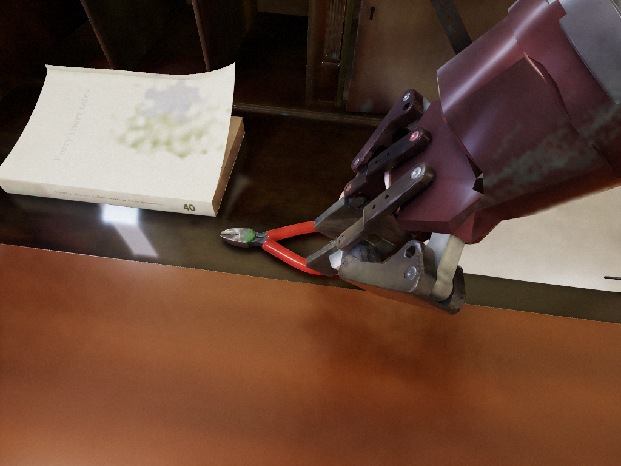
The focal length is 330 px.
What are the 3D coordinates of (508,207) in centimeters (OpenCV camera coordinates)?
(7.3, -0.9, 12.1)

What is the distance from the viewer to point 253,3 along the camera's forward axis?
51.7 cm

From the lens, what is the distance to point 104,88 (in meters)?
0.330

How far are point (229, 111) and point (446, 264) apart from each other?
0.850 feet

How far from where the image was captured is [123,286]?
0.257 meters

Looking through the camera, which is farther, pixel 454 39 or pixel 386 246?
pixel 386 246

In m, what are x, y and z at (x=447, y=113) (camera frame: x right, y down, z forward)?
(0.048, -0.042, 0.117)

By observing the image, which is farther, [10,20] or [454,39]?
[10,20]

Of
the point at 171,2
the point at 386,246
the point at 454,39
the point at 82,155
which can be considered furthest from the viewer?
the point at 171,2

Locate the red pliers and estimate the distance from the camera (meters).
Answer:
[243, 238], 0.279 meters

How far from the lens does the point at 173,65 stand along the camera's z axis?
43.9 centimetres

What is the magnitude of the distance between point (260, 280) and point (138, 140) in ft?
0.600

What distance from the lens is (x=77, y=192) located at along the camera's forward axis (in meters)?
0.294

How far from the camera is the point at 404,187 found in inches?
5.86

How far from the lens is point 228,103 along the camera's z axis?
31.5 cm

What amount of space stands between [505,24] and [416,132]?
0.188 ft

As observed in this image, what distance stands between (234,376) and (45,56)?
498 millimetres

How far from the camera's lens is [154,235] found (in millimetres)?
288

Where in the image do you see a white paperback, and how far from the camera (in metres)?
(121, 159), 0.305 metres
